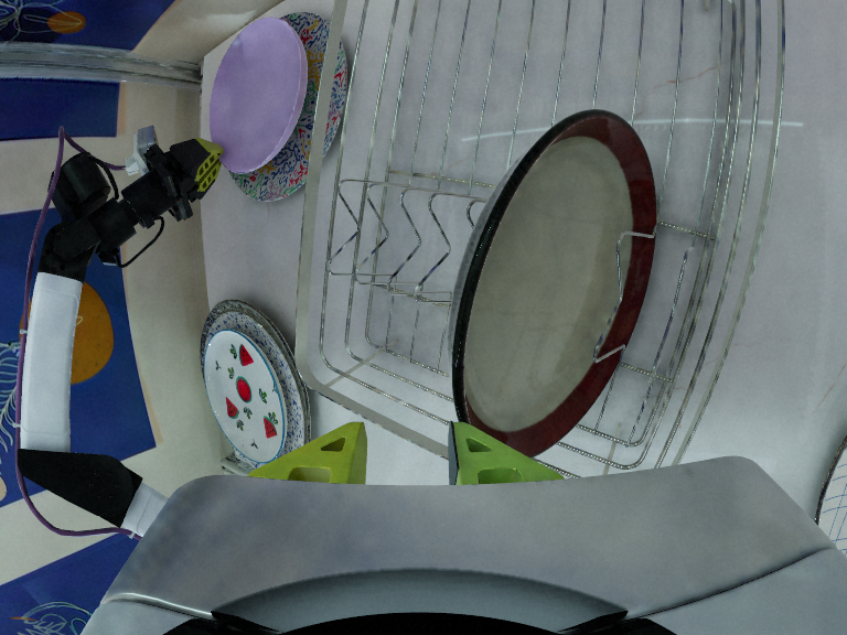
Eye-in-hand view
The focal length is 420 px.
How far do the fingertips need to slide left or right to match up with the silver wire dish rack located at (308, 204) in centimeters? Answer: left by 9
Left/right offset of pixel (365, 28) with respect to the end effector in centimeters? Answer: left by 6
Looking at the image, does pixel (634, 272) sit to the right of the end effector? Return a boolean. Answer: True
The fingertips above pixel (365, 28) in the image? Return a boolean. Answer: False
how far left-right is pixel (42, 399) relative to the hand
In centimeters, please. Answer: left by 37
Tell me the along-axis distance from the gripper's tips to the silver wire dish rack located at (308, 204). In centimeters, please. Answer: 23
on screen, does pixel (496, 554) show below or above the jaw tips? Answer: Below
